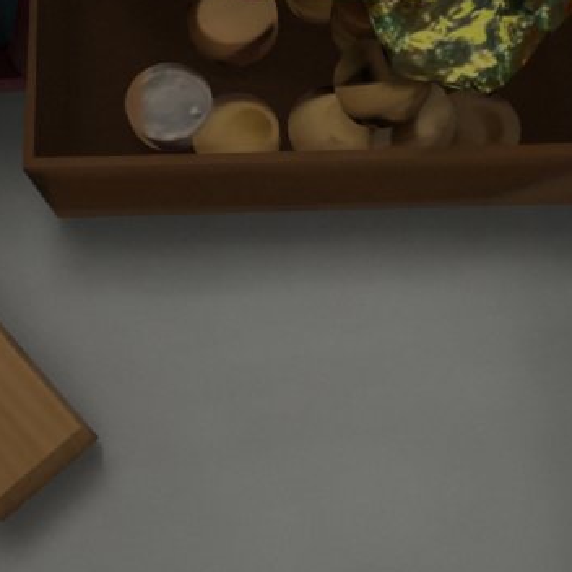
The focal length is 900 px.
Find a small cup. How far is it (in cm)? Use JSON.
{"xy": [363, 99], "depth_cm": 37.2}
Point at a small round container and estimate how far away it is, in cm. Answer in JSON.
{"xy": [164, 117], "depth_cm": 38.8}
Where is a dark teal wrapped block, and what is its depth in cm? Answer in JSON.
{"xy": [0, 13], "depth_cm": 35.4}
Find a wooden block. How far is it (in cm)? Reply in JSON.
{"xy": [7, 439], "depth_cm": 34.4}
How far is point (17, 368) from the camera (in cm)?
35.0
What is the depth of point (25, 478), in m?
0.344
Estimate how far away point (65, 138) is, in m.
0.395
